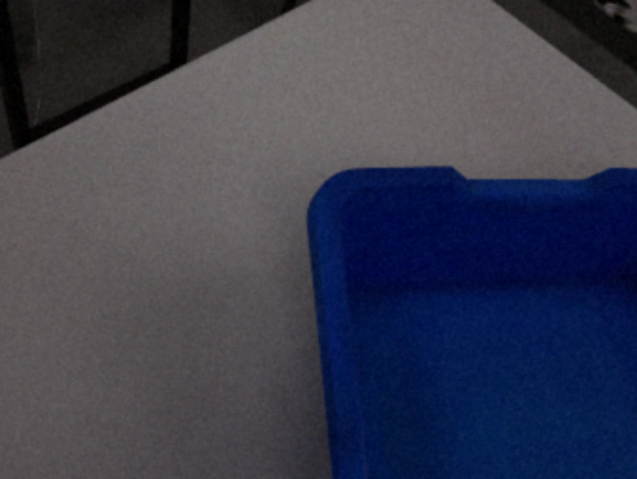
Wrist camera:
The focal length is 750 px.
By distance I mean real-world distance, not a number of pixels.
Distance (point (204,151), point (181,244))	63 millimetres
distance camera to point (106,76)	1425 millimetres
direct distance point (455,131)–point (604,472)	220 millimetres
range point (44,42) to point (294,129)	1145 millimetres
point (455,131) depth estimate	485 millimetres
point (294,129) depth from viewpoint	462 millimetres
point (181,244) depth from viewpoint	407 millimetres
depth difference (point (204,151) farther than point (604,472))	61 millimetres
